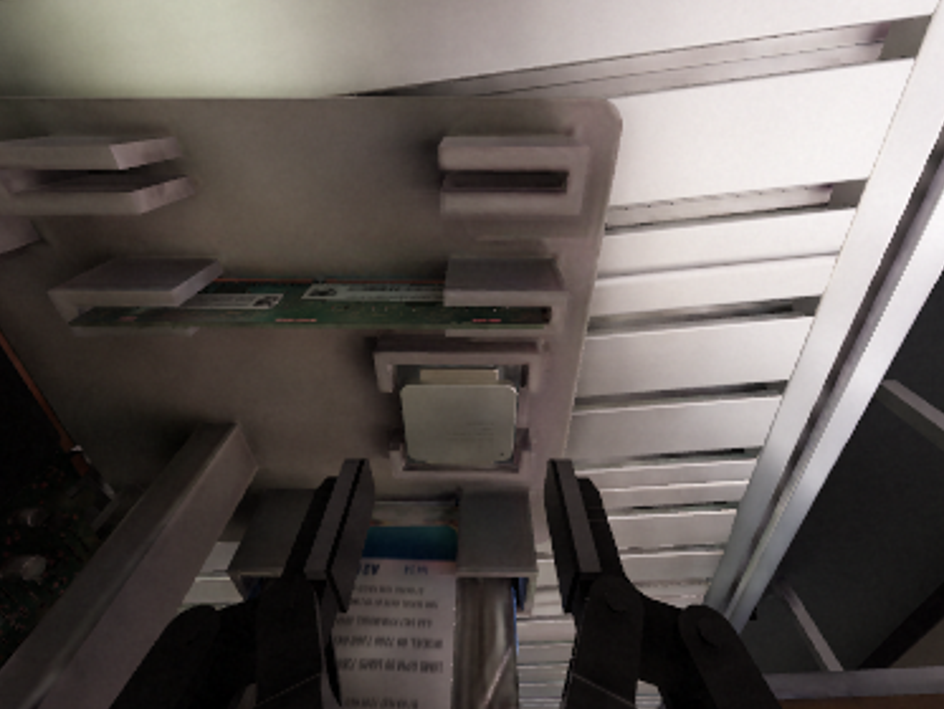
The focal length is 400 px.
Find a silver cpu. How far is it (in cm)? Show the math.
Pixel: (449, 421)
Endpoints: (403, 415), (515, 415)
Span in the image = 515 − 403 = 112 px
Real span ≈ 4.2 cm
Distance from the camera = focal length × real span ÷ span in the image = 400 × 4.2 ÷ 112 = 15.0 cm
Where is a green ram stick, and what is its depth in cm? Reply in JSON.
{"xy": [231, 297], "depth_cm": 12.3}
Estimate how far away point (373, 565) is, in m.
0.171
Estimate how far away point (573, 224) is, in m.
0.126
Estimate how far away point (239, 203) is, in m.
0.123
